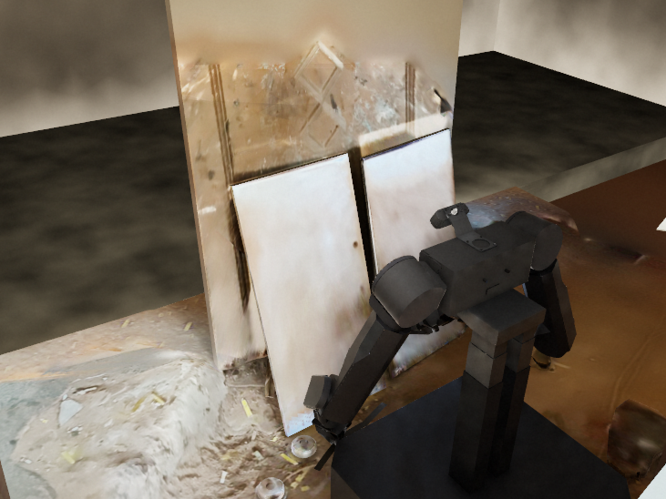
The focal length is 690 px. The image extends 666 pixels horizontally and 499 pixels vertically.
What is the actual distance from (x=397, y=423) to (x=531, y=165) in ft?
7.317

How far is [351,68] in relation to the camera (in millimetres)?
2038

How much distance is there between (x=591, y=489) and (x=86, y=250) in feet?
6.935

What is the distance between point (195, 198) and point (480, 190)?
1.887 meters

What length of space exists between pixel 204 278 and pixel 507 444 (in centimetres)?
98.7

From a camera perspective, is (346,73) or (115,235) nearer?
(346,73)

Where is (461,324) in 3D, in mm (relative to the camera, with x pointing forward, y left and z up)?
(2668, -498, -291)

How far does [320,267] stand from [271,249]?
0.184 meters

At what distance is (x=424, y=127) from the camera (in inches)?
90.92

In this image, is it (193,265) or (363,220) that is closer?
(363,220)

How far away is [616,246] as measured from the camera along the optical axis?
10.893ft

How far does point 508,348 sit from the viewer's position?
1597mm

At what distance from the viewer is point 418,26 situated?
2109 mm

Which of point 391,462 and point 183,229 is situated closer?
point 391,462

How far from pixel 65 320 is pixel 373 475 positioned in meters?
1.293

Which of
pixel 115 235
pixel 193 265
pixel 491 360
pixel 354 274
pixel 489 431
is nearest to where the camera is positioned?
pixel 491 360

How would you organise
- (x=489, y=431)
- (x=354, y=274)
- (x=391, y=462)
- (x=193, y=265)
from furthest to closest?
1. (x=193, y=265)
2. (x=354, y=274)
3. (x=391, y=462)
4. (x=489, y=431)

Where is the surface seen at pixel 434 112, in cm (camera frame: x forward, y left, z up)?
(230.6, -33.8, 45.8)

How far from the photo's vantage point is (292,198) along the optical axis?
205.5 cm

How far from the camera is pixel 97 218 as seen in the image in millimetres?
3129

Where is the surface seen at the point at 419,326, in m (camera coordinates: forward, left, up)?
(2.079, -0.261, -0.232)

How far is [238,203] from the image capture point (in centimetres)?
195.9

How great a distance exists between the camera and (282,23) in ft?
6.069
